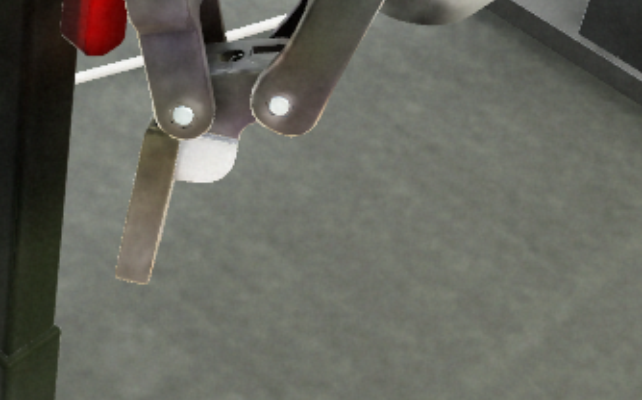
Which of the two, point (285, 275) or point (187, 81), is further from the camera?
point (285, 275)
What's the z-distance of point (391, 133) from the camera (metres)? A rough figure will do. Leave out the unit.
1.6
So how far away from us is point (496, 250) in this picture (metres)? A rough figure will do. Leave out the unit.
1.5
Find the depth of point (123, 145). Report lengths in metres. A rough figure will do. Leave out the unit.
1.6
